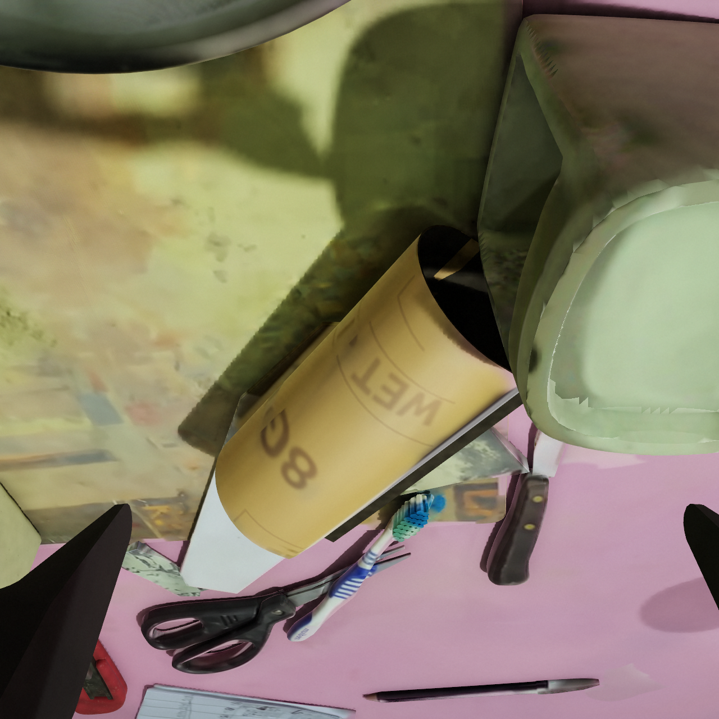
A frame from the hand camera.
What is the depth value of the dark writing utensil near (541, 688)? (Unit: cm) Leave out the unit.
52.4
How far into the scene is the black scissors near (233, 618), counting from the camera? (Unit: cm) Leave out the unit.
43.8
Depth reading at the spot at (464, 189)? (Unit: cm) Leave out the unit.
23.4
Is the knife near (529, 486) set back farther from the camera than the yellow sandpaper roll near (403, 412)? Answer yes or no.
Yes.
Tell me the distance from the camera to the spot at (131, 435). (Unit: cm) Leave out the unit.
32.4
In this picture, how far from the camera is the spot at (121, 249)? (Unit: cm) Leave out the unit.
25.2
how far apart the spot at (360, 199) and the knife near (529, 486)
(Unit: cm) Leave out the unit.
17.2
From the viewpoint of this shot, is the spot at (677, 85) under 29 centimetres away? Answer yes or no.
Yes.
